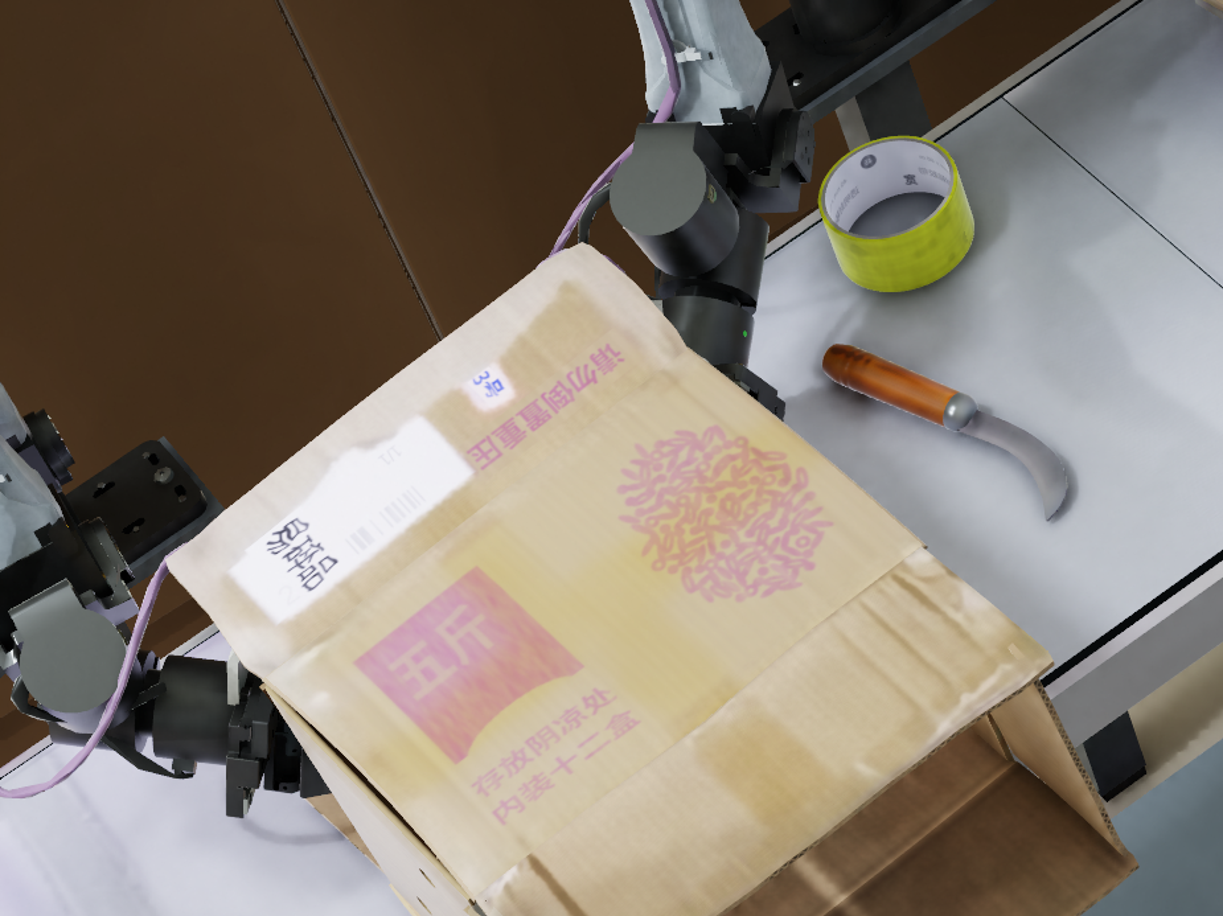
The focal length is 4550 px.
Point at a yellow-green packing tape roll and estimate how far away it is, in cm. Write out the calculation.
Pixel: (842, 198)
Opposite edges: (870, 141), (922, 285)
Span in the image = sqrt((922 - 870)^2 + (285 - 141)^2) = 153 px
Actual span ≈ 9.5 cm
Distance from the camera = focal length * actual span / span in the image = 4550 * 9.5 / 153 = 282.5 cm
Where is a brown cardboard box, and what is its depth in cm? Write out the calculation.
Pixel: (620, 759)
Opposite edges: (411, 913), (892, 514)
Span in the image = sqrt((892 - 411)^2 + (913 - 514)^2) = 625 px
Actual span ≈ 34.2 cm
Distance from the camera = focal length * actual span / span in the image = 4550 * 34.2 / 625 = 249.0 cm
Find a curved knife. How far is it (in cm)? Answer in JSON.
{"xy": [870, 380], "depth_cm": 262.9}
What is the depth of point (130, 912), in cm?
255.8
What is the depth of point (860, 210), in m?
2.742
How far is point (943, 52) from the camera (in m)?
3.746
